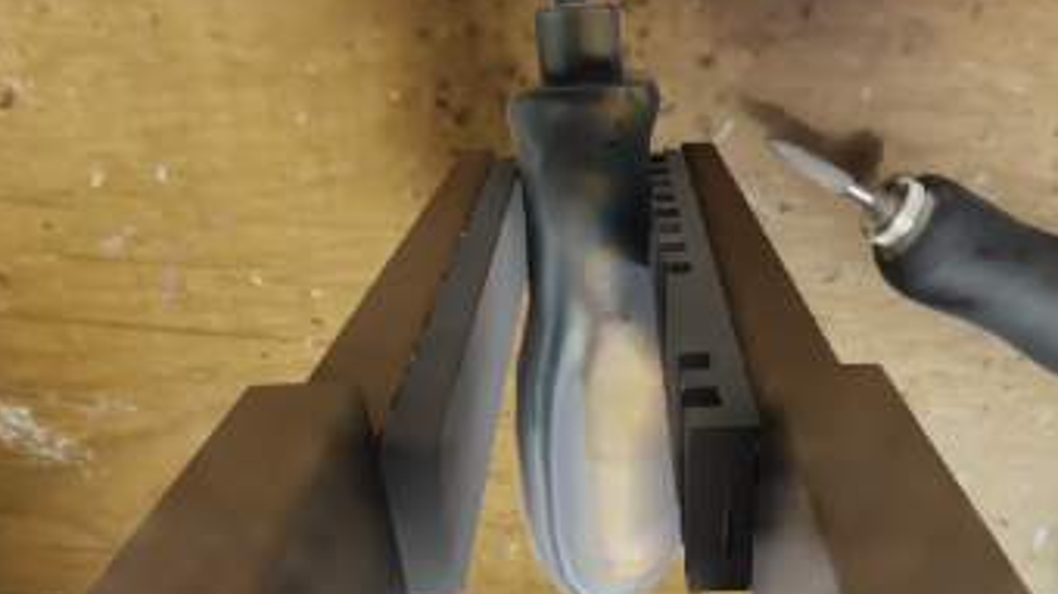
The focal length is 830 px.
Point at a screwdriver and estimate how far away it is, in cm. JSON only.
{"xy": [577, 132], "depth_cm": 7.7}
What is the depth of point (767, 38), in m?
0.142
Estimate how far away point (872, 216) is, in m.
0.142
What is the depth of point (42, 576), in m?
0.194
